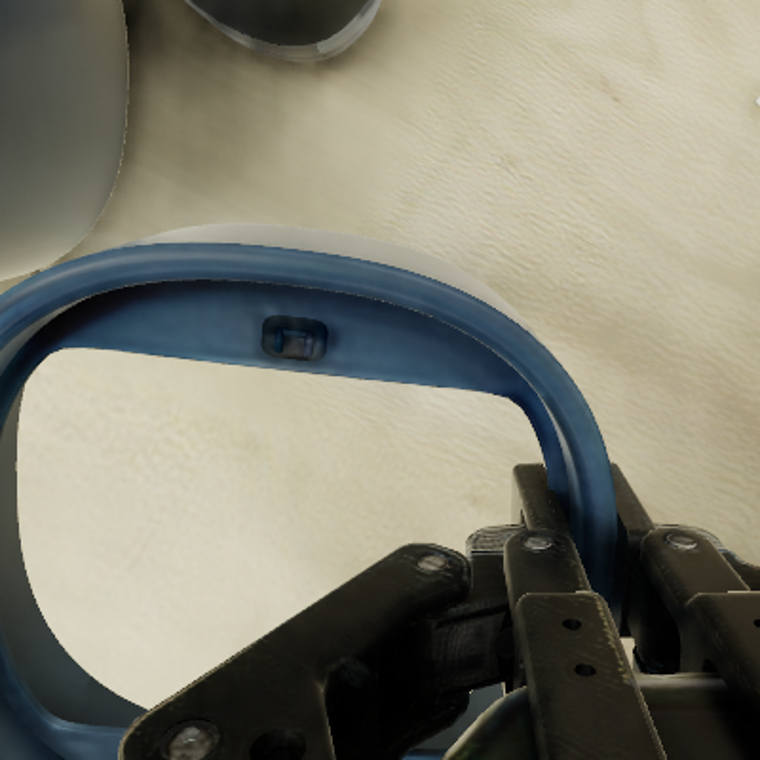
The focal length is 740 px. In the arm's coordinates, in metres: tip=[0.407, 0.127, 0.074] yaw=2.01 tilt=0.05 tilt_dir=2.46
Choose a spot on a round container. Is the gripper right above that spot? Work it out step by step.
Round container: pixel (56, 82)
Where the gripper would land: (498, 388)
Offset right in the picture ≈ -0.120 m
Offset up in the picture ≈ 0.095 m
Picture right, in the arm's axes = (cos(yaw), sin(yaw)) = (cos(2.01), sin(2.01)) = (-0.425, 0.905)
Picture up, in the arm's axes = (-sin(yaw), cos(yaw)) = (-0.905, -0.425)
Move = offset right * picture right + offset up * picture up = -0.120 * (-0.425, 0.905) + 0.095 * (-0.905, -0.425) = (-0.035, -0.149) m
Goal = tip + move = (0.407, 0.127) + (-0.035, -0.149) = (0.372, -0.022) m
Length of the move = sqrt((-0.035)^2 + (-0.149)^2) = 0.153 m
Lined up (within 0.02 m)? 0.153 >= 0.02, so no
